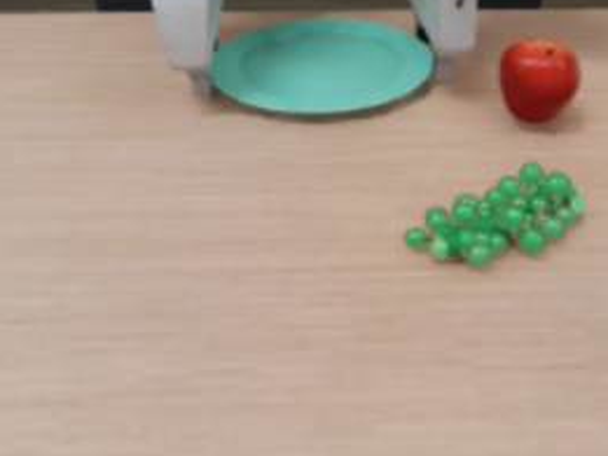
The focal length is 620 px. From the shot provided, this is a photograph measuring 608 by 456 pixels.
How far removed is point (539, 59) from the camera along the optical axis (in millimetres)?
525

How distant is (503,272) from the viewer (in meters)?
0.417

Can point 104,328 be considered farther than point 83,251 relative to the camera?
No

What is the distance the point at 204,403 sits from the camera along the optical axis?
0.355 metres

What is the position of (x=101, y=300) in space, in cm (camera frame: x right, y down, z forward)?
(-12.8, 4.7, 42.7)

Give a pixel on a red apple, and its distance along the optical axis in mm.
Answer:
(541,85), 524 mm

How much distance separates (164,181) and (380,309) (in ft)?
0.754

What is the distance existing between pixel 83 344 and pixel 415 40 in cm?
49.6

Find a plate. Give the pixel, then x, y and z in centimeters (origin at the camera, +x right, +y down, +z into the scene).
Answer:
[270,59], at (-3.2, -18.8, 70.4)

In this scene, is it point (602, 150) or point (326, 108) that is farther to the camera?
point (326, 108)

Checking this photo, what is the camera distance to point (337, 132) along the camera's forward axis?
0.580 metres

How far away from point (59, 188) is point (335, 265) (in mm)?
248

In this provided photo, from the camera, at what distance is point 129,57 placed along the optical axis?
0.742 meters

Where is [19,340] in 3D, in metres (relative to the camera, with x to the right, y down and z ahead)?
(-0.170, 0.068, 0.405)

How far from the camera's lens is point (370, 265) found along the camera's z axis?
1.421 feet

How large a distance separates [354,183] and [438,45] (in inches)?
6.65

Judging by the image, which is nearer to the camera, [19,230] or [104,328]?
[104,328]

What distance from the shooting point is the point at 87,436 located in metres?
0.346

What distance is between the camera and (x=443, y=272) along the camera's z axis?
1.384ft
